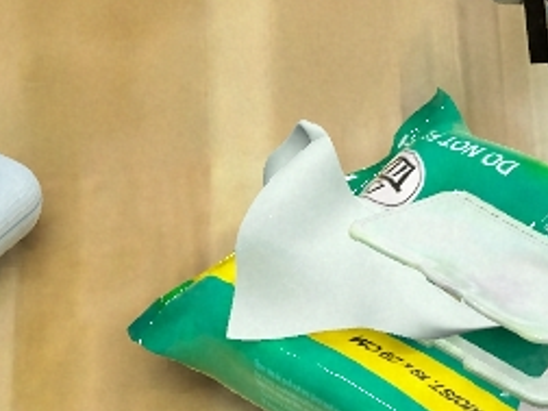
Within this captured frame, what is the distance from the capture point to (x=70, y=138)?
6.541ft

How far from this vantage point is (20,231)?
1935 mm

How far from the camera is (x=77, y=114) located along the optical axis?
2005 millimetres

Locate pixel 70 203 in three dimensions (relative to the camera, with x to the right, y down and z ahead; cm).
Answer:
(-8.3, -0.1, 196.3)

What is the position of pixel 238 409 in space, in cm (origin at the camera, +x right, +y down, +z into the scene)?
(-1.4, 7.9, 186.0)

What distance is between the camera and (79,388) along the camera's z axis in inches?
73.99

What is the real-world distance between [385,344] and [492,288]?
52 mm

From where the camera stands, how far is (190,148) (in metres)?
1.98

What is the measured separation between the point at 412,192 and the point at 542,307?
0.11 m

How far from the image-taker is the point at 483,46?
6.588ft

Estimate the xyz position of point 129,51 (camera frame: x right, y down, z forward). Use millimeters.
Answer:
(-61, -65, 2032)

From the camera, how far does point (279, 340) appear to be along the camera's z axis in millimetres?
1823

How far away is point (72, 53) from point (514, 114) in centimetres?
19.5

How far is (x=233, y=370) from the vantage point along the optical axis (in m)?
1.84

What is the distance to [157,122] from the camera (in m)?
2.00
